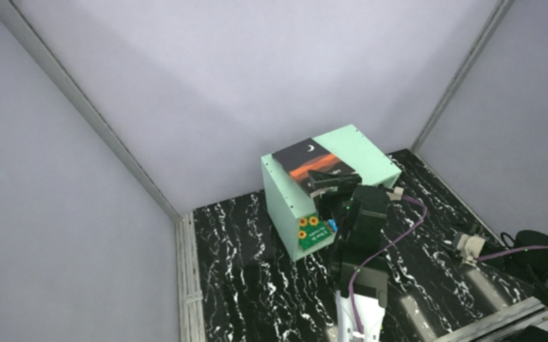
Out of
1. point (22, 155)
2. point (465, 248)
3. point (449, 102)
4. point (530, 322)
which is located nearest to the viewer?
point (22, 155)

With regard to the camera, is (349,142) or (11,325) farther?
(349,142)

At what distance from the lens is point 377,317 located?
31.6 centimetres

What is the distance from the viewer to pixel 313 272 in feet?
2.746

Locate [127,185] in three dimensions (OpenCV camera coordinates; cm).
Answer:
(-43.6, 4.4, 68.4)

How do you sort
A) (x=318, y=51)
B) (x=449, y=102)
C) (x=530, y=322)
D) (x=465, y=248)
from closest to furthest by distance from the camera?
(x=465, y=248)
(x=318, y=51)
(x=530, y=322)
(x=449, y=102)

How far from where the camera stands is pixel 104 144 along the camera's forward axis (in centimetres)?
62.3

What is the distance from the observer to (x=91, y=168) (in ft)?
1.763

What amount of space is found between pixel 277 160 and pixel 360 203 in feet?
1.142

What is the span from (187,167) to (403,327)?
888mm

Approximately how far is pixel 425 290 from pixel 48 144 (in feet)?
3.610

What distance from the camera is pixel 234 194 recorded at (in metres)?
1.049

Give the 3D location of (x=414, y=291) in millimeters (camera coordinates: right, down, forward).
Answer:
(479, 412, 783)

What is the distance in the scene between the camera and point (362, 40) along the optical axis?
67.4 cm

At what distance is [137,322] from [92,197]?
32.0 centimetres

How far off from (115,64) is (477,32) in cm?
110.4

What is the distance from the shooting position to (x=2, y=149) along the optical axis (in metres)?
0.343

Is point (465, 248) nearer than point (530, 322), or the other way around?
point (465, 248)

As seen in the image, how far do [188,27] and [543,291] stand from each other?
94.3 cm

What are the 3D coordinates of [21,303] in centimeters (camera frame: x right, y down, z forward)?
(-34.1, 17.9, 31.2)

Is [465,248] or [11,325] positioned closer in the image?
[11,325]

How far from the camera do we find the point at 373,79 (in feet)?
2.614

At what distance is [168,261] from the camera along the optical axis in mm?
837
